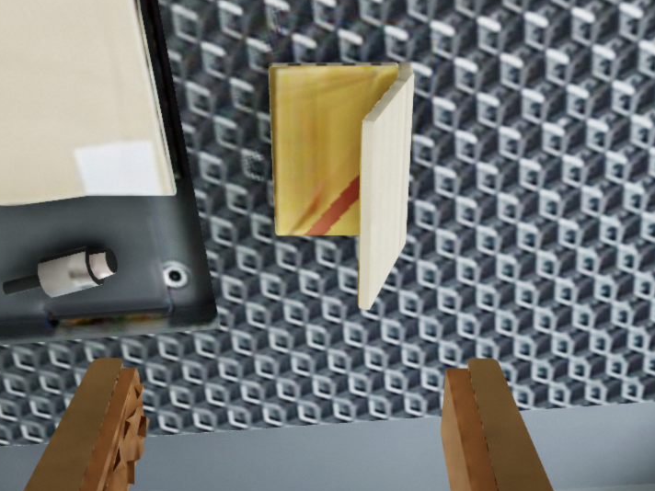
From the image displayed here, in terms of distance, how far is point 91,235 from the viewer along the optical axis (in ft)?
0.630

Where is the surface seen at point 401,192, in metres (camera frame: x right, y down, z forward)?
(0.015, -0.010, 0.164)

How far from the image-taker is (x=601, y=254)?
0.185 meters

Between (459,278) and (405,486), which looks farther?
(405,486)

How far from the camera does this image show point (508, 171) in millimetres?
175

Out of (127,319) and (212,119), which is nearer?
(212,119)

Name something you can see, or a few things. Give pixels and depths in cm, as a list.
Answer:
- small metal cylinder (91, 270): 18.7 cm

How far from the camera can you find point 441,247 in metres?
0.184

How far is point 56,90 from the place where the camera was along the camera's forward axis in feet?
0.532

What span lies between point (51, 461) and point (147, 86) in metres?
0.083

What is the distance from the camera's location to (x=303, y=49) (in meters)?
0.161

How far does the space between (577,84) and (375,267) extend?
0.055 metres

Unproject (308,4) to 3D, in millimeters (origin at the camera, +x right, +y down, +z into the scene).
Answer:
(-4, -45, 157)

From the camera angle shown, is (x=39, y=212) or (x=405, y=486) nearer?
(x=39, y=212)

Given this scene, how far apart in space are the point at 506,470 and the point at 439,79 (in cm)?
8.8

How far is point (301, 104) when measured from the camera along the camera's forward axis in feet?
0.539

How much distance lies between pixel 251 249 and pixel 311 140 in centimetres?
3.0

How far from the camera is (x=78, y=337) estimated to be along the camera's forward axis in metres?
0.197
